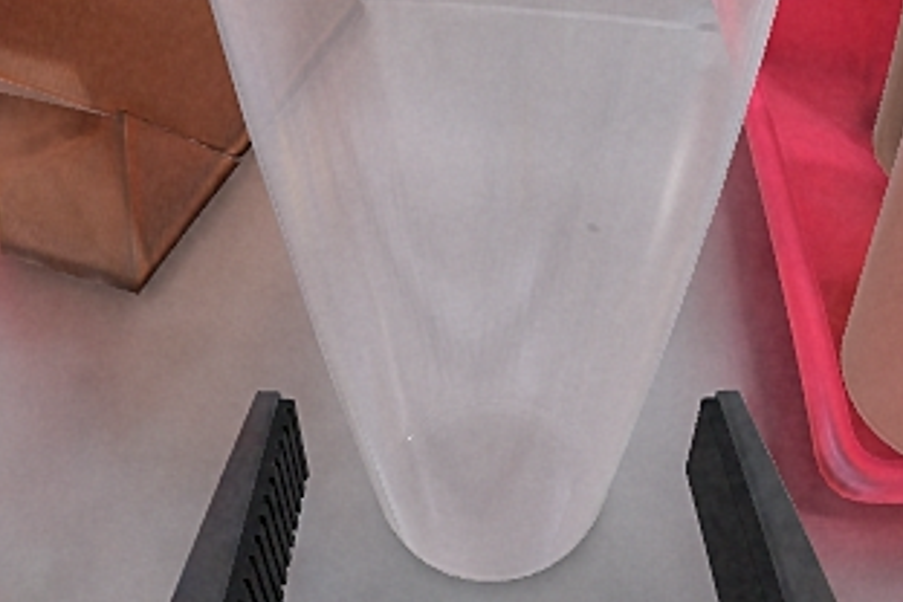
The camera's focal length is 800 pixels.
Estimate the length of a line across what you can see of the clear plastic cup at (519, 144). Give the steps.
Real span ≈ 6.7 cm
Edge pixels: (280, 232), (763, 56)
Span in pixels = √((763 - 280)² + (232 - 56)²) = 514 px
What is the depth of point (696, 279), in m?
0.257
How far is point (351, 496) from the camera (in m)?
0.197
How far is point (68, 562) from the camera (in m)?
0.176
